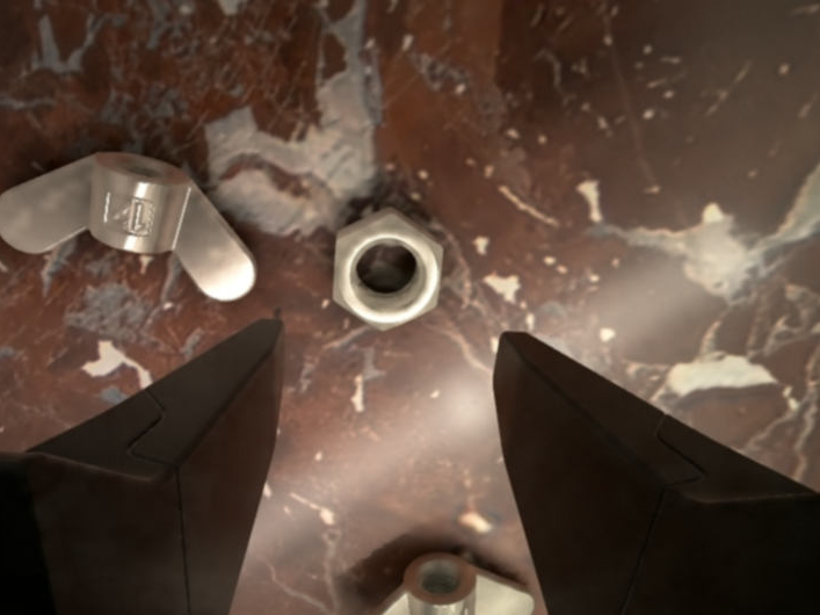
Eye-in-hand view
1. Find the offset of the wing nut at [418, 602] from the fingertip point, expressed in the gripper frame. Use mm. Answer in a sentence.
To land the fingertips on the wing nut at [418, 602], translate the gripper 9 millimeters to the right, 84 millimeters down and 21 millimeters forward.
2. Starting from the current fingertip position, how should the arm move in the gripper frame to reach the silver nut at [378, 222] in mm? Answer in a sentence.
Reaching the silver nut at [378, 222] means the fingers travel 1 millimeter to the left, 11 millimeters up and 39 millimeters forward.
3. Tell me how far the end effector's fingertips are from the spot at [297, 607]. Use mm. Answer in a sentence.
The spot at [297, 607] is located 111 millimeters from the end effector's fingertips.
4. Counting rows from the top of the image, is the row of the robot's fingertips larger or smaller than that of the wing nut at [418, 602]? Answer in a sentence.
The row number is smaller for the robot's fingertips.
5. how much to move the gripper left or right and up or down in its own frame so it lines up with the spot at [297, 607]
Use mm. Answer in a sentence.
The sideways and vertical offset from the gripper's axis to the spot at [297, 607] is 24 millimeters to the left and 103 millimeters down.
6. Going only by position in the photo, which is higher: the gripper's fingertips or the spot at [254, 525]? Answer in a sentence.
The gripper's fingertips are higher in the photo.
